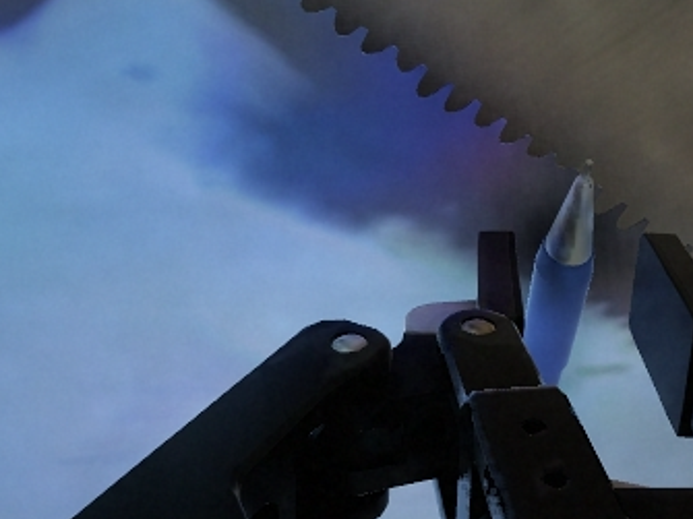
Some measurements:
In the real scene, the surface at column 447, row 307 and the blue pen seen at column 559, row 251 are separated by 1.2 inches, point to point.
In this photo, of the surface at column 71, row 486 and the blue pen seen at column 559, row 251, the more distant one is the surface at column 71, row 486.
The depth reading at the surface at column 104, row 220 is 6.7 inches.
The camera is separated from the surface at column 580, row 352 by 8.3 inches.
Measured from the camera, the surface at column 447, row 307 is 5.5 inches away.
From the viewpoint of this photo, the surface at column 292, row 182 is 6.6 inches away.
